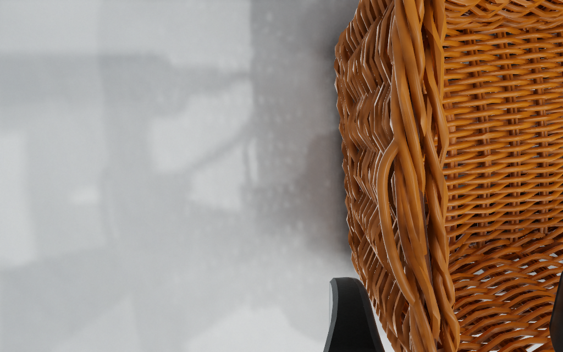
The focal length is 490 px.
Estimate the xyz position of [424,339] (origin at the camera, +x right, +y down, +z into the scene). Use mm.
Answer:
(42, 48, 143)

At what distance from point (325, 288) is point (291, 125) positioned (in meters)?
0.081

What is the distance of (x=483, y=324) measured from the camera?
21.2 cm

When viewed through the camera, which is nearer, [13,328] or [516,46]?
[13,328]

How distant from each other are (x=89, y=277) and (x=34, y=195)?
0.126 ft

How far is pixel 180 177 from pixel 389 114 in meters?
0.095

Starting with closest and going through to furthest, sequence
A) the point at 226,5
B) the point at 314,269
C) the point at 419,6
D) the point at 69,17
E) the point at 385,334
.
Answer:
the point at 419,6 < the point at 69,17 < the point at 226,5 < the point at 314,269 < the point at 385,334

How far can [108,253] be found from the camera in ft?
0.644

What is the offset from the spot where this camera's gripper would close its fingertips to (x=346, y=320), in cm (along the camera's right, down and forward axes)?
(-3.1, -0.3, -2.8)

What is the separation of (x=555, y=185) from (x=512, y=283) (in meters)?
0.073

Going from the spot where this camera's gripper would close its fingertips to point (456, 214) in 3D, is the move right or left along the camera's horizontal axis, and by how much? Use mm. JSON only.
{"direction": "right", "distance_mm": 45}

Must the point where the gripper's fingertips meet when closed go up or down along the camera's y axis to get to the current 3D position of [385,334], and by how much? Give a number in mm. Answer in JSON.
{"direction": "down", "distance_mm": 53}

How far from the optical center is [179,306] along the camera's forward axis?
21.0cm

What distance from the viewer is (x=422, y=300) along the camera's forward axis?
14.5 cm

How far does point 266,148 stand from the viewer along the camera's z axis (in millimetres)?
221

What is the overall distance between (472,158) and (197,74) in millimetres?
143

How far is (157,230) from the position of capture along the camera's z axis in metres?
0.204

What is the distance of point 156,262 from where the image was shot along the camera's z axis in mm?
205

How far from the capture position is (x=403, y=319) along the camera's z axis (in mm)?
171

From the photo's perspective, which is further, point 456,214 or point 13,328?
point 456,214

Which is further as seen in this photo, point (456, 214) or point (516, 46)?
point (516, 46)

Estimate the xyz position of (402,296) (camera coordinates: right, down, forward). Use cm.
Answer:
(4.2, 4.2, 16.9)

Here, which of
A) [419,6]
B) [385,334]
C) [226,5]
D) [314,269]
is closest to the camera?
[419,6]

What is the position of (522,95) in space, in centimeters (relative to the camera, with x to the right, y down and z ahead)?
(13.2, -4.4, 26.7)

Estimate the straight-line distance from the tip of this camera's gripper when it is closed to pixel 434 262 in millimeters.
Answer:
25

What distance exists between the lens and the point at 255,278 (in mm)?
223

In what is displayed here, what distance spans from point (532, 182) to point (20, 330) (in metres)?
0.260
